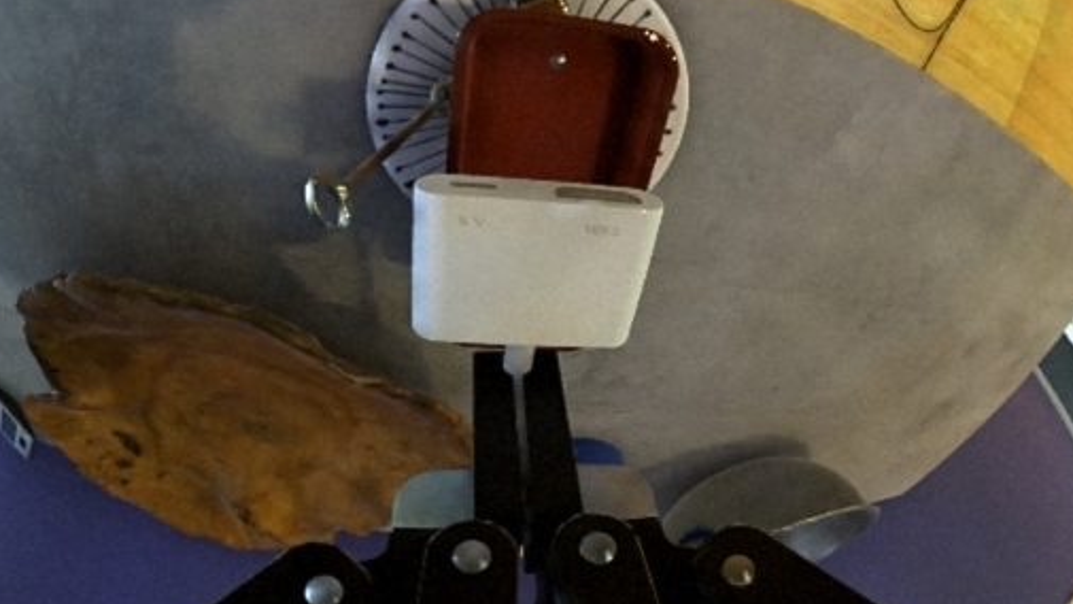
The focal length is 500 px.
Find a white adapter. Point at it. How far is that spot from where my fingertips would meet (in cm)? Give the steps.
Where the fingertips would meet: pixel (512, 385), depth ~ 9.8 cm
White adapter: pixel (534, 252), depth ~ 7.2 cm
Ahead = object depth - fingertip depth = 7.2 - 9.8 = -2.6 cm
Right of the fingertips ~ 0.1 cm
Down from the fingertips ~ -2.7 cm
Distance = sqrt(ahead**2 + right**2 + down**2) = sqrt((-2.6)**2 + 0.1**2 + (-2.7)**2) = 3.7 cm
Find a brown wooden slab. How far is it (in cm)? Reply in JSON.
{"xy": [209, 417], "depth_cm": 26.4}
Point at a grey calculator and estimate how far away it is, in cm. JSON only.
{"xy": [13, 420], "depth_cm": 28.9}
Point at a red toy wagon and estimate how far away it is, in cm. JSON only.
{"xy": [559, 79], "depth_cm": 11.7}
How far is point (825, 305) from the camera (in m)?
0.213
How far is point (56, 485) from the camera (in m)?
0.350
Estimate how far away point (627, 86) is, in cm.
11.7
